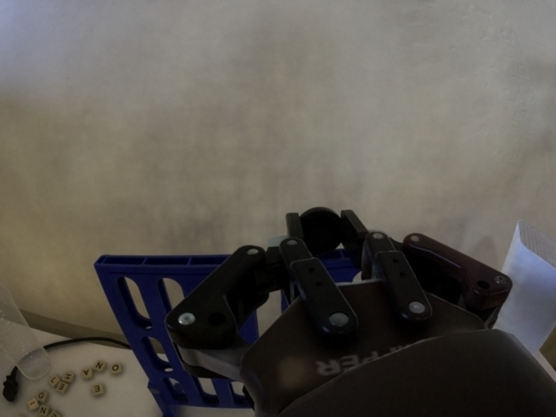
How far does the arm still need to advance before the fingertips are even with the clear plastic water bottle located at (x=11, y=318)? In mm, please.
28

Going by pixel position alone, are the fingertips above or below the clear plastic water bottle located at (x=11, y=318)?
above

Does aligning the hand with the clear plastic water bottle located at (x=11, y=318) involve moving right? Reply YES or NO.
NO

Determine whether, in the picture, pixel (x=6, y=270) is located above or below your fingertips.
below

